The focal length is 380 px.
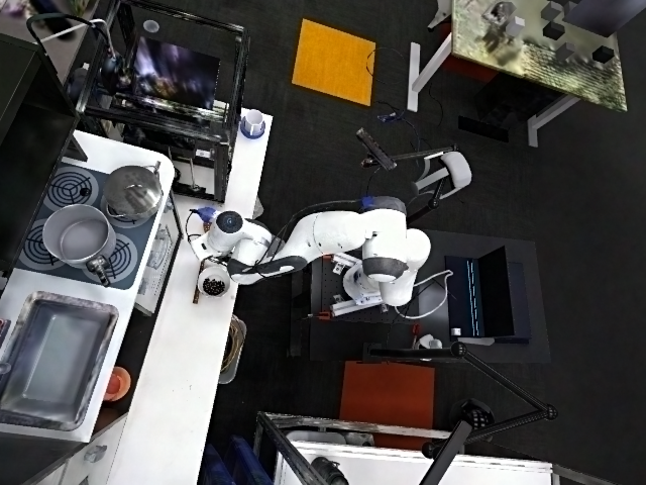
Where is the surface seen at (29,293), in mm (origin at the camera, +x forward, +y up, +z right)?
(812, -107, -620)

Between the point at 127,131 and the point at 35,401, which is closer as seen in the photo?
the point at 35,401

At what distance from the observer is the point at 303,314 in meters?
2.363

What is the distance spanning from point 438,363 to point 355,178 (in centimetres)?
136.9

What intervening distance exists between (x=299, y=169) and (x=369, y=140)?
139.7 centimetres

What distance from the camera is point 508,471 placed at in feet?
5.453

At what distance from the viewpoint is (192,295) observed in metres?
1.391

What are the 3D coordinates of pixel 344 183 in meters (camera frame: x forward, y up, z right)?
(2.684, 0.415, 0.154)

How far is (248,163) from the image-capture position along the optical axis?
1585mm

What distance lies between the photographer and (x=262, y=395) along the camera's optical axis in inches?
85.86

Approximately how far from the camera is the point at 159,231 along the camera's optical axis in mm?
953

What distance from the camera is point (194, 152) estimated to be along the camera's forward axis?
1156mm

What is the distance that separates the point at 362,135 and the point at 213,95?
19.11 inches

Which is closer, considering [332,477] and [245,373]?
[332,477]

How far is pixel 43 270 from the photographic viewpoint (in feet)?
2.723

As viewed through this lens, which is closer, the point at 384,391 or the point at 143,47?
the point at 143,47

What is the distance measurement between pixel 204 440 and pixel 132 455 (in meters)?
0.218
